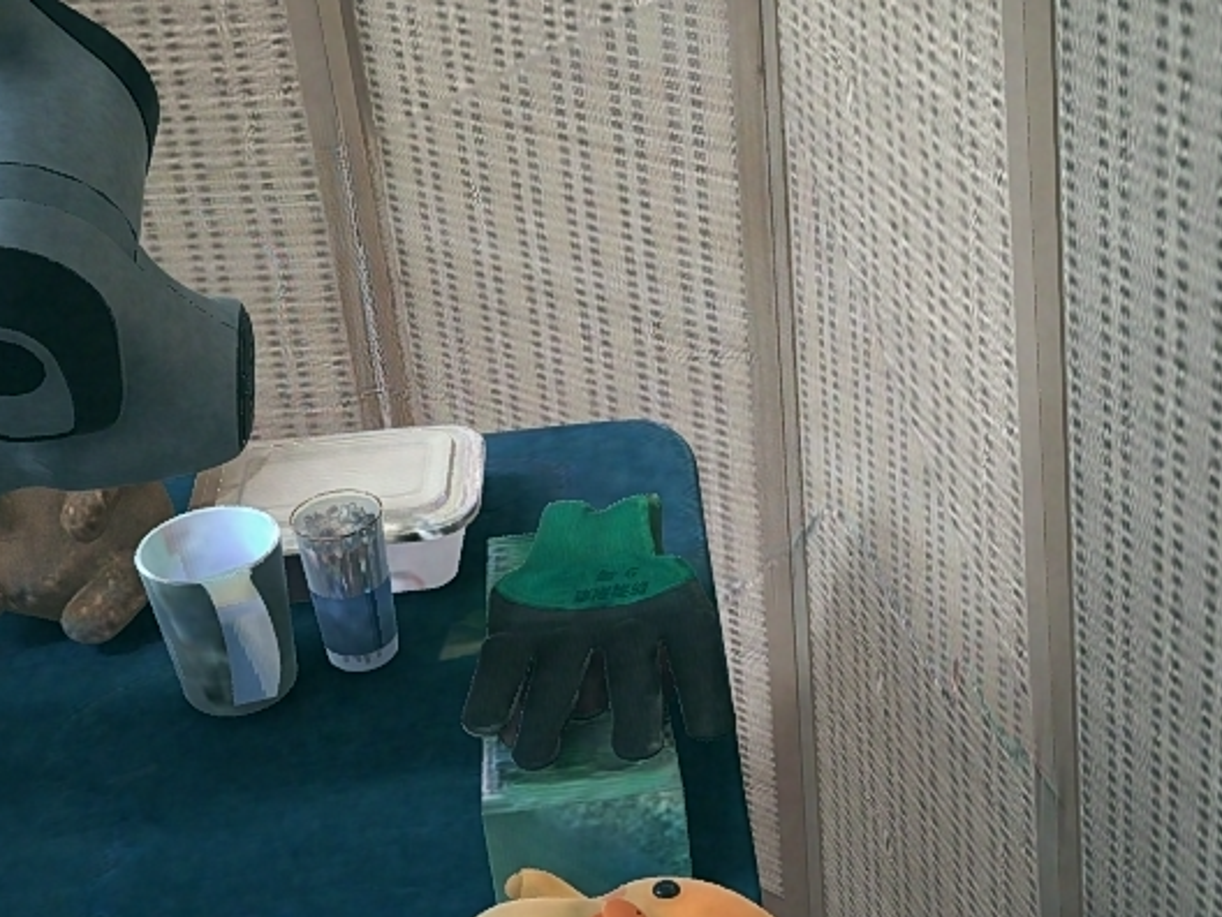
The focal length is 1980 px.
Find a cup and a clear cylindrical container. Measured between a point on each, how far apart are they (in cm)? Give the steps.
Cup: at (230, 580), depth ≈ 107.1 cm
Clear cylindrical container: at (334, 593), depth ≈ 112.5 cm
Difference in the image plane ≈ 4.6 cm
Depth difference = 112.5 - 107.1 = 5.4 cm
Total distance = sqrt(difference in the image plane^2 + depth difference^2) = sqrt(4.6^2 + 5.4^2) = 7.1 cm
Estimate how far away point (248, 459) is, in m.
1.254
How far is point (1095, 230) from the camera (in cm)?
105.0
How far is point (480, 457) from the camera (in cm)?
125.1
